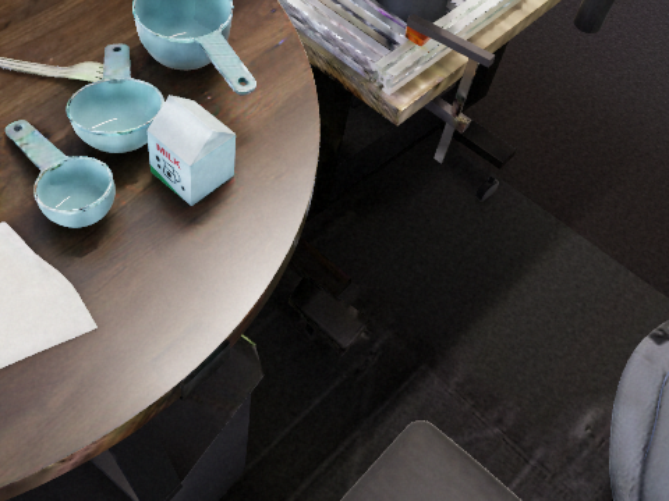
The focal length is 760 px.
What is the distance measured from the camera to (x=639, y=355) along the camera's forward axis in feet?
4.494

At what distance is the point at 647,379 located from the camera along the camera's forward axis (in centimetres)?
133.4

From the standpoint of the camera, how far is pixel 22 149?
629 mm

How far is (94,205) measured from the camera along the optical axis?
0.584 meters

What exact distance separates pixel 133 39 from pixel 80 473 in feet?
1.778

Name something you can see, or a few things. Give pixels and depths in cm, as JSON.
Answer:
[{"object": "fork", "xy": [85, 73], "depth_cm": 69.2}, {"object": "large teal measuring cup", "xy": [184, 35], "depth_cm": 75.2}, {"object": "small teal measuring cup", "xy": [91, 198], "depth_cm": 62.6}, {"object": "milk carton", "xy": [202, 162], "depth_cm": 60.7}]

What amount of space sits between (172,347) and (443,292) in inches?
55.30

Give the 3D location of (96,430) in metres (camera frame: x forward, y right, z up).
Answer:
(0.523, -0.164, -0.125)

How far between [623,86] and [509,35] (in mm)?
1388

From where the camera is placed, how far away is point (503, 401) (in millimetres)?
1765

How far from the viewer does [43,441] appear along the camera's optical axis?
0.514 m

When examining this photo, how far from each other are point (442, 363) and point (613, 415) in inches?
20.76

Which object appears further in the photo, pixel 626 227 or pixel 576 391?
pixel 626 227

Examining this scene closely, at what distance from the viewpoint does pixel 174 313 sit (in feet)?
1.908

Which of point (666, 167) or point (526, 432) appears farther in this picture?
point (666, 167)

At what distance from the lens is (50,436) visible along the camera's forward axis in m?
0.517

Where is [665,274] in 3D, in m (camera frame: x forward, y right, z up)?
(2.038, 0.867, -0.064)

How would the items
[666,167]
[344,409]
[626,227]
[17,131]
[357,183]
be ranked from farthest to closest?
[666,167] > [626,227] > [357,183] > [344,409] > [17,131]
